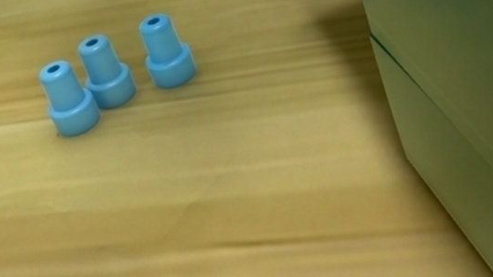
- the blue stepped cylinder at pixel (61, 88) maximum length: 4.2 centimetres
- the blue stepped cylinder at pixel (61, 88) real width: 2.3 centimetres
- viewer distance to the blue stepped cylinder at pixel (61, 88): 47.2 centimetres
